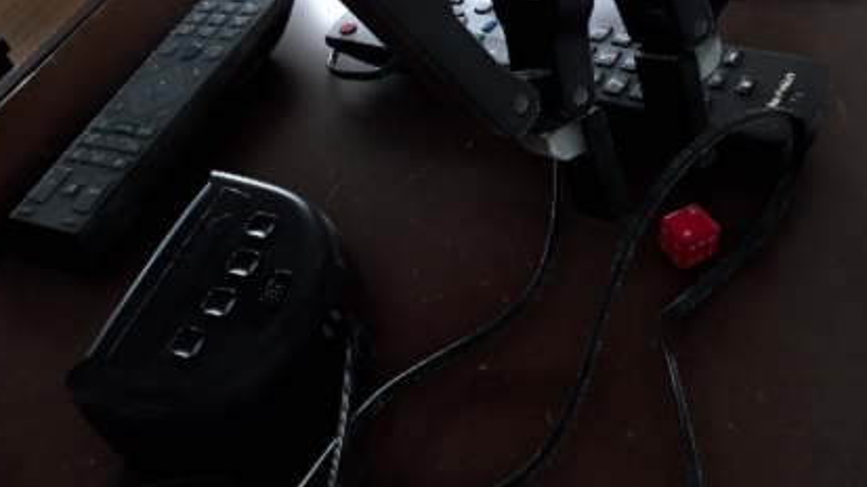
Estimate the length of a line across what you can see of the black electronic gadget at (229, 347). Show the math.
True size ≈ 9.2 cm
Endpoints: (149, 461), (324, 216)
Size in pixels = √((324 - 149)² + (461 - 216)²) = 301 px
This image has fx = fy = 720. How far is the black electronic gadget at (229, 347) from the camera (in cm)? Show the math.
Distance from the camera = focal length × true size / size in pixels = 720 × 9.2 / 301 = 22.0 cm
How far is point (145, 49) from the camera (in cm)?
36.1
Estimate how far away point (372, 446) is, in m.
0.22
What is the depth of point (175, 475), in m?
0.23
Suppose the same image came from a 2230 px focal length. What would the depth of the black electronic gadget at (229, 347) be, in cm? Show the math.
Distance from the camera = focal length × true size / size in pixels = 2230 × 9.2 / 301 = 68.2 cm
